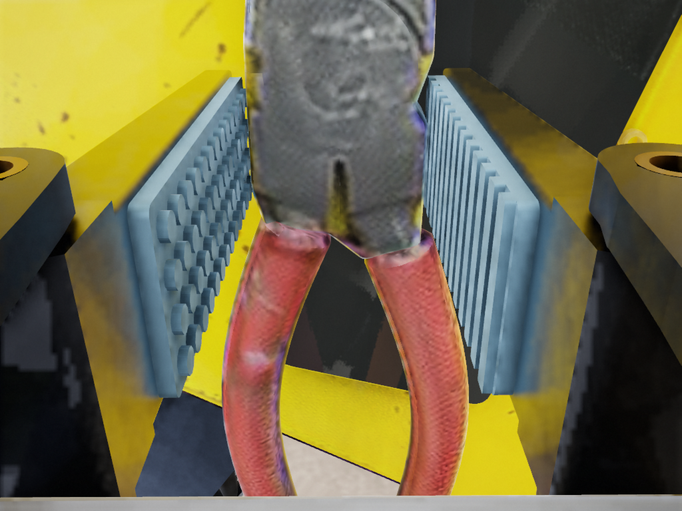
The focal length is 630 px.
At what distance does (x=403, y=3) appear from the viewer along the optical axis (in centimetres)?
9.8

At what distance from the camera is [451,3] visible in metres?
0.14

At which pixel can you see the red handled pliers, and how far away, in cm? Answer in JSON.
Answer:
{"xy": [331, 157], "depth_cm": 11.0}

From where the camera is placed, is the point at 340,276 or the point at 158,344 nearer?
the point at 158,344

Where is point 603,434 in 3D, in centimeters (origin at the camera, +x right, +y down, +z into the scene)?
(2.1, 1.4, 5.0)

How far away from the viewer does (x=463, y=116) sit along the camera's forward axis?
0.08m

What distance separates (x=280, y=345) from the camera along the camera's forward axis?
128 mm

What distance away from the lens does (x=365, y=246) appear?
11.8 centimetres

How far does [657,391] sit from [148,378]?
0.149 feet

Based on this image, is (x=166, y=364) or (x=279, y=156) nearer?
(x=166, y=364)

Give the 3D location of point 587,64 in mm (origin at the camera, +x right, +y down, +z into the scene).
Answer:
(57, -45, 147)

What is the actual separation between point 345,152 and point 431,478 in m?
0.08

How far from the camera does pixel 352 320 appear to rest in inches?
7.04

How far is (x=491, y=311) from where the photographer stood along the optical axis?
0.06 m

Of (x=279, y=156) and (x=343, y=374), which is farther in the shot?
(x=343, y=374)

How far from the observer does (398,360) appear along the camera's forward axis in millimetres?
185

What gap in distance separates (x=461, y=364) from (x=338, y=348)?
0.06 meters
